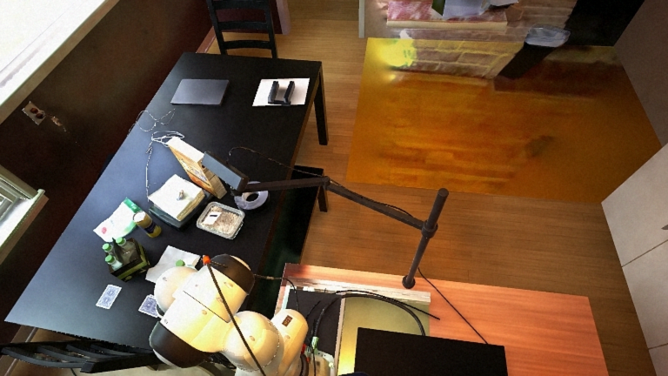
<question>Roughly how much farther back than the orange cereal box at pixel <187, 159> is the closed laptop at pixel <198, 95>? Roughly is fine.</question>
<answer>around 2 ft</answer>
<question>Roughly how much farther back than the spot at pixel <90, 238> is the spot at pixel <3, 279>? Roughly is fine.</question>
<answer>around 1 ft</answer>
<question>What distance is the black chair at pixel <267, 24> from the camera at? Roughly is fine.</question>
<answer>around 7 ft</answer>
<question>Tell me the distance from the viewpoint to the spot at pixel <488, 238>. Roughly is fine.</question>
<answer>around 7 ft</answer>
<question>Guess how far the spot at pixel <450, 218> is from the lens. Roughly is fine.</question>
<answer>around 8 ft</answer>
